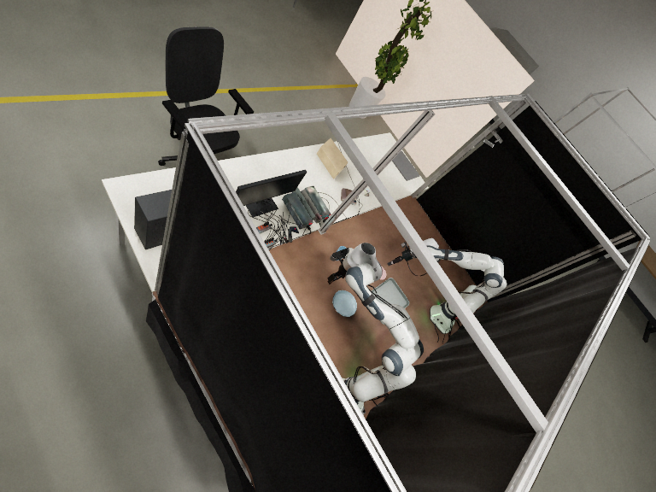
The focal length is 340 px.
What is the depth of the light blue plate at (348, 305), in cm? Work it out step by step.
Physical size ≈ 18.4 cm
Opposite edges: (335, 293), (354, 312)
Size in pixels = √((354 - 335)² + (312 - 293)²) = 27 px
Distance = focal length · physical size / size in pixels = 340 · 18.4 / 27 = 231.7 cm
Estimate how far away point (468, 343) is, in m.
2.177
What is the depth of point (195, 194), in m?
0.962
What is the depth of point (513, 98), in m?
2.193
